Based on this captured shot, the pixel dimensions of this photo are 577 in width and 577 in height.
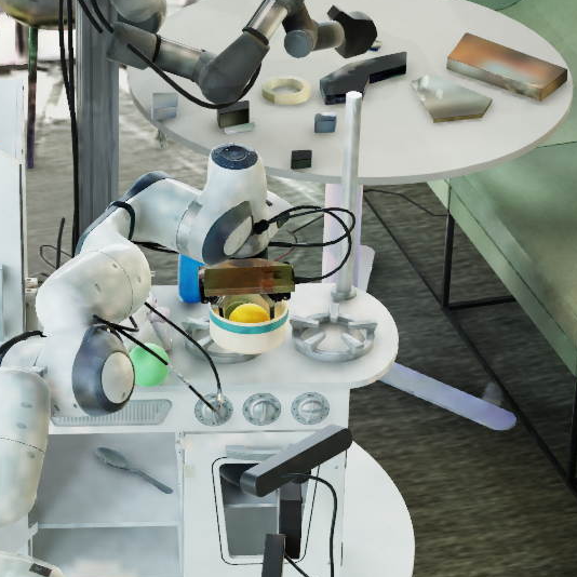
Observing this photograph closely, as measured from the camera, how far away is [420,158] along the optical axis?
19.002 ft

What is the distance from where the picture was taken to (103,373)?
362.4 centimetres

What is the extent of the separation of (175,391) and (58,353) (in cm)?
55.5

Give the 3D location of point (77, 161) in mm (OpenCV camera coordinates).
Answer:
(-463, -278, 6001)

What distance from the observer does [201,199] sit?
394.9 cm

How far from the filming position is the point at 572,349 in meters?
5.950

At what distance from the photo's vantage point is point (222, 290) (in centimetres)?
403.8

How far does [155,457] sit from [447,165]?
4.928 ft

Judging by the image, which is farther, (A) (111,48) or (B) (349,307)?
(A) (111,48)

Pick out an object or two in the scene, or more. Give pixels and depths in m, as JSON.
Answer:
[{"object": "grey spoon", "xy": [107, 457], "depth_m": 4.468}, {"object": "black angular block", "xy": [358, 77], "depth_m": 6.064}, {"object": "flat angular slab", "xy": [446, 105], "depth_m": 5.989}, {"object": "rectangular box", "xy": [510, 76], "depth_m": 6.080}]

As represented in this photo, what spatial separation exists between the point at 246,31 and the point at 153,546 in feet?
4.700

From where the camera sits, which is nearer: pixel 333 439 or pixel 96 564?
pixel 333 439

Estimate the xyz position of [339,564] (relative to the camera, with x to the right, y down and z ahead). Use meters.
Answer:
(0.082, 0.442, 4.377)

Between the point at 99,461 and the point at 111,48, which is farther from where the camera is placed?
the point at 111,48

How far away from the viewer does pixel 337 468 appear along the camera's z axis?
4282 millimetres

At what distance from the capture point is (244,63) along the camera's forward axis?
5.526 m

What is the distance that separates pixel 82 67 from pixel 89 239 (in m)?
2.086

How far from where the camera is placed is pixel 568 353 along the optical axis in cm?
597.1
